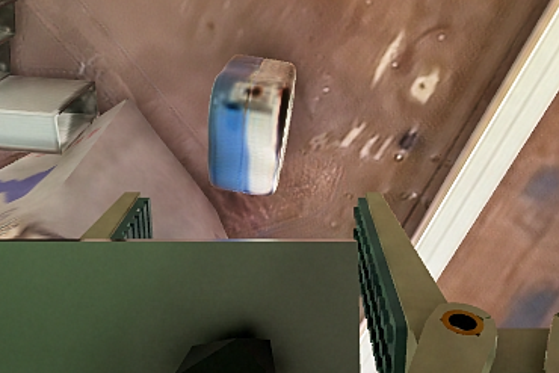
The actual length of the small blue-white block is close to 5.6 centimetres.
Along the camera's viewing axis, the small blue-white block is 19.3 centimetres out.
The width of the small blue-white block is 2.9 centimetres.
